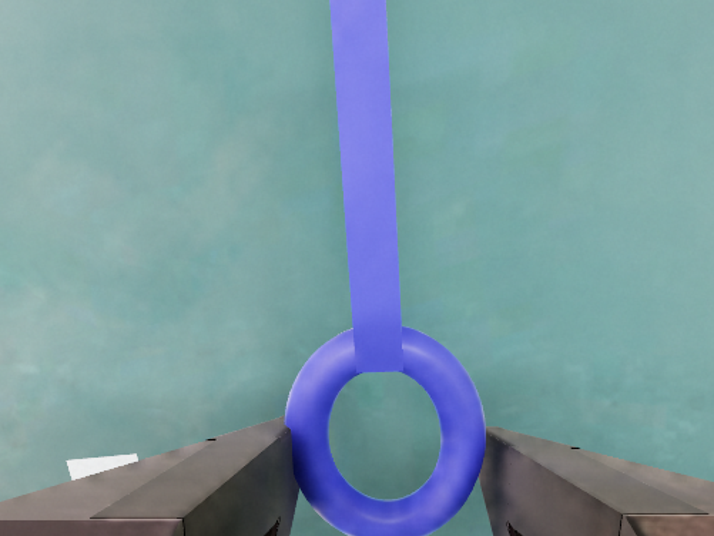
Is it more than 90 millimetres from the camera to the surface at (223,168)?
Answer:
yes
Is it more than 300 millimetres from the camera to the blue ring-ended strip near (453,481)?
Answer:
no
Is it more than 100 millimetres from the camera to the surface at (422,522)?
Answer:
yes
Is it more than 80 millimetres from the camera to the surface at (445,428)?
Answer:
yes
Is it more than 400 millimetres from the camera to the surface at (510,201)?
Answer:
no
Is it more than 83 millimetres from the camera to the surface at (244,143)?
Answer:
yes
